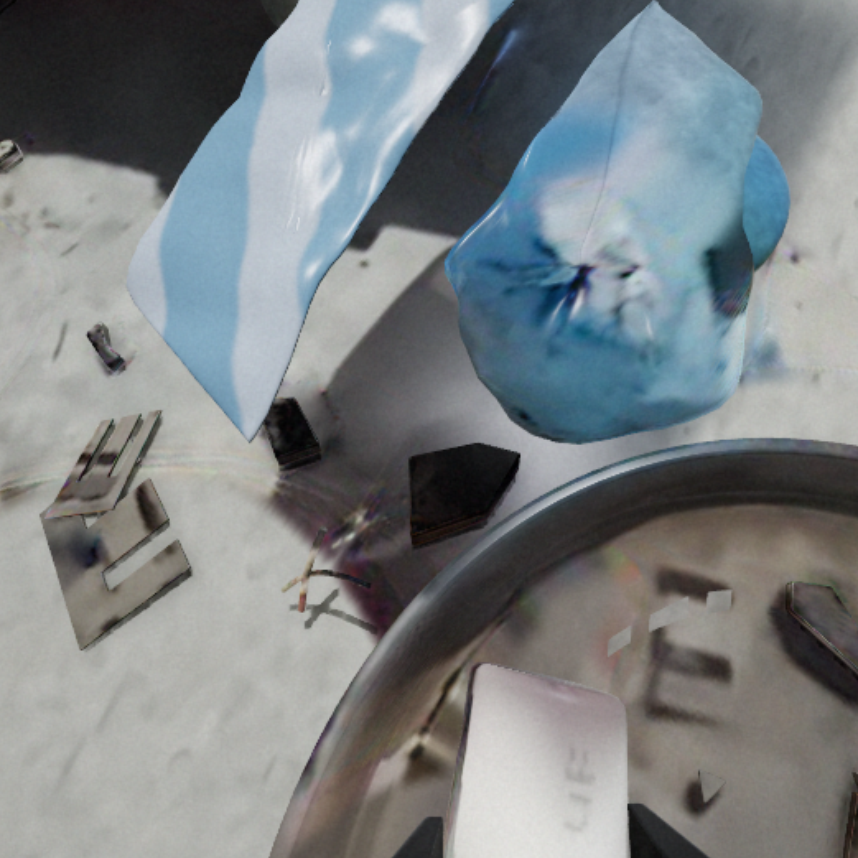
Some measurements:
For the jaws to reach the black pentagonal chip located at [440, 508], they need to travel 23 mm to the left, 45 mm up and 68 mm forward.
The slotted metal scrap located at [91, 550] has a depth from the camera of 162 mm.
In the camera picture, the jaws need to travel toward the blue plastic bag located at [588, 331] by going up.
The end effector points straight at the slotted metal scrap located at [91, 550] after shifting 127 mm to the left and 32 mm up.
